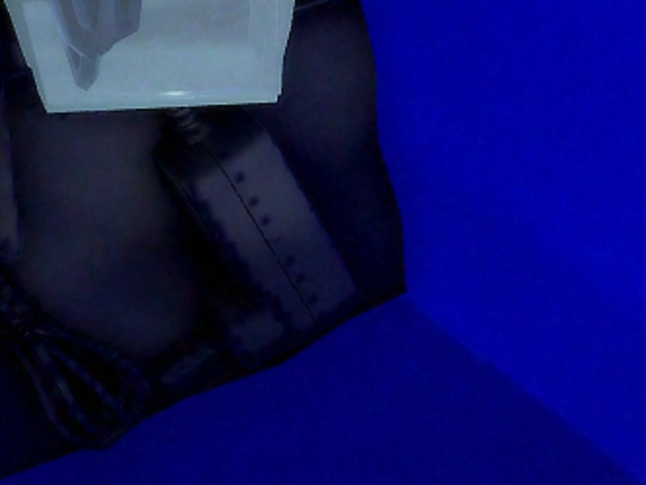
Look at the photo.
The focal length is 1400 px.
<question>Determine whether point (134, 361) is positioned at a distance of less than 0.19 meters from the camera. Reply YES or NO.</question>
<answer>NO</answer>
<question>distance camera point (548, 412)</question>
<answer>Depth: 0.347 meters.</answer>
